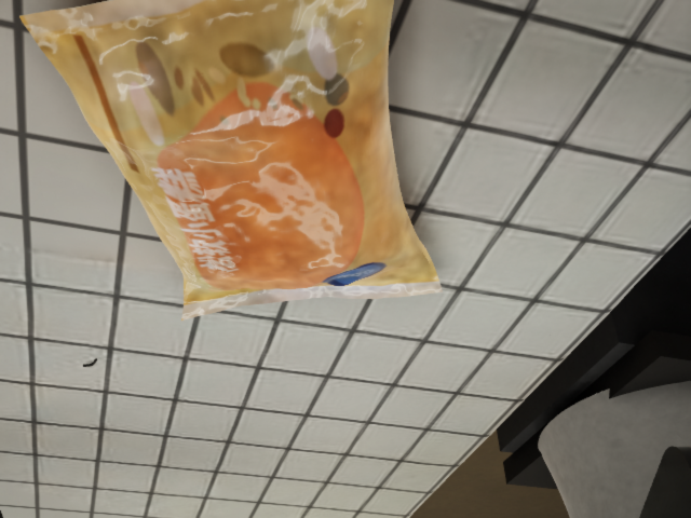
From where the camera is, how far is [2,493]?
21.39 inches

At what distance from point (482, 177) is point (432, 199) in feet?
0.072

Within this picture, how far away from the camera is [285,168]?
24.5cm

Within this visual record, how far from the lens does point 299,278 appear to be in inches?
11.80

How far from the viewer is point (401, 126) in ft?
0.928

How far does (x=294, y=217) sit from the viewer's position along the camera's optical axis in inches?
10.40

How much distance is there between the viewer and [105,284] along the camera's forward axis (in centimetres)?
35.4

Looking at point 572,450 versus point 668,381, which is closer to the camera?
point 668,381

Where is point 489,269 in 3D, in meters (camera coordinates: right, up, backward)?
(0.065, -0.005, -0.352)

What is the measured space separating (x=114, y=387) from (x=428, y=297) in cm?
18.5

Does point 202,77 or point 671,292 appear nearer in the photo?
point 202,77

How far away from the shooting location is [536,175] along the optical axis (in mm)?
305

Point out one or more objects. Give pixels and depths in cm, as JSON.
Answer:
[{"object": "orange food packet", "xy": [301, 91], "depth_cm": 22.8}]

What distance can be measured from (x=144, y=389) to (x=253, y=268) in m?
0.175

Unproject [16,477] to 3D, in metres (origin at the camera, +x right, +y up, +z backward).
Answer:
(-0.221, -0.147, -0.522)

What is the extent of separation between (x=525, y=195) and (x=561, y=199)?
1.6 centimetres

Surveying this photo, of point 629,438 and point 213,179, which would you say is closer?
point 213,179

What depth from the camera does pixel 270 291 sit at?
1.087 feet
